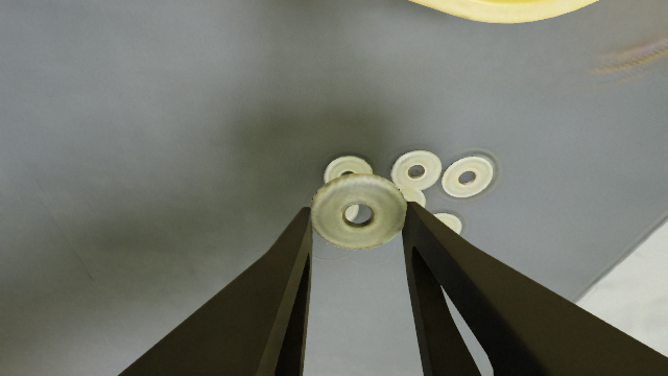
camera to the washer at x=394, y=210 distance pls
Around 107mm.
Judging from the image, how far is the washer at x=394, y=210 from the surface at x=286, y=347?
Around 51mm.
How far does the surface at x=424, y=271 lie from the point of view of this shot?
Around 98mm.
